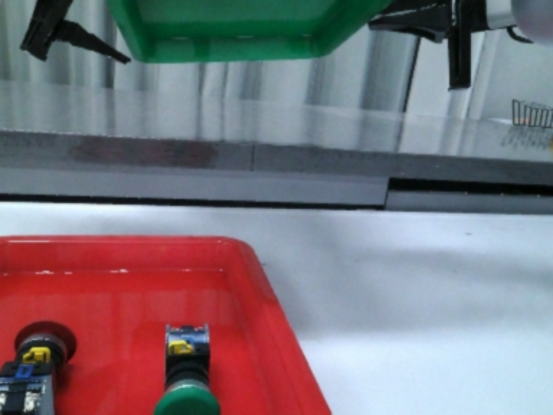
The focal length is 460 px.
With the red button seen at (18, 391) set to zero depth, the surface at (389, 277) sits at 26 centimeters.
Measured from the camera, the closer of the surface at (457, 48) and the green button seen at (174, 401) is the green button seen at (174, 401).
The camera sees the surface at (140, 363) at a depth of 32 centimeters.
The distance from the camera to the surface at (215, 297) is 42 centimeters.
As for the surface at (546, 399) and the surface at (249, 131), the farther away is the surface at (249, 131).
The depth of the surface at (45, 42) is 42 centimeters.
From the surface at (389, 277) to the red button seen at (18, 391) it is 37 centimeters.
